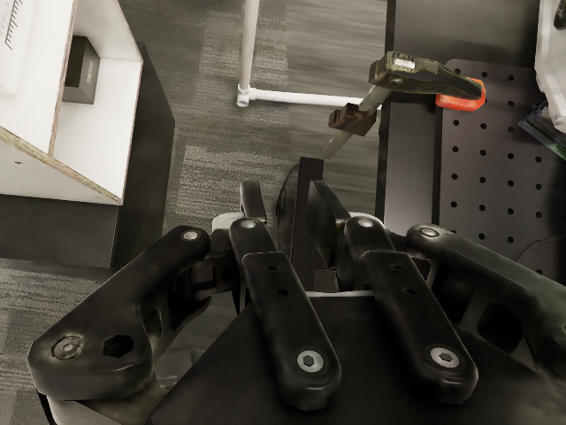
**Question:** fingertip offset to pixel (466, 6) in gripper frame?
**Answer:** 225 mm right, 80 mm up and 262 mm forward

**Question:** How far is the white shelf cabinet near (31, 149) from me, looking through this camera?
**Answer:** about 394 mm

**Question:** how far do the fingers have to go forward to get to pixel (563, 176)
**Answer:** about 143 mm

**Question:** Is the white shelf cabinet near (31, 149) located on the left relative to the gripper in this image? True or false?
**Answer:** true

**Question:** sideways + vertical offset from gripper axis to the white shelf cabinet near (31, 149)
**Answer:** 227 mm left and 54 mm down

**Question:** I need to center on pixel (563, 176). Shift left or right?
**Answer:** right

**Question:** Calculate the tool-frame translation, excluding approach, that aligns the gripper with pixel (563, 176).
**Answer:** 282 mm right and 56 mm down

